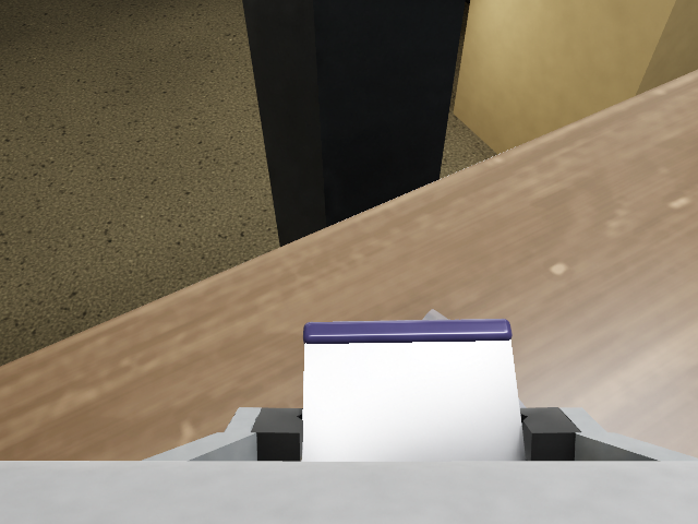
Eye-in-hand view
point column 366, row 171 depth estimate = 59.5 cm
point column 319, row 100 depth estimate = 50.1 cm
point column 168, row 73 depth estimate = 185.7 cm
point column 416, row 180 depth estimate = 64.7 cm
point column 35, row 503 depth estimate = 7.2 cm
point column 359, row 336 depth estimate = 13.2 cm
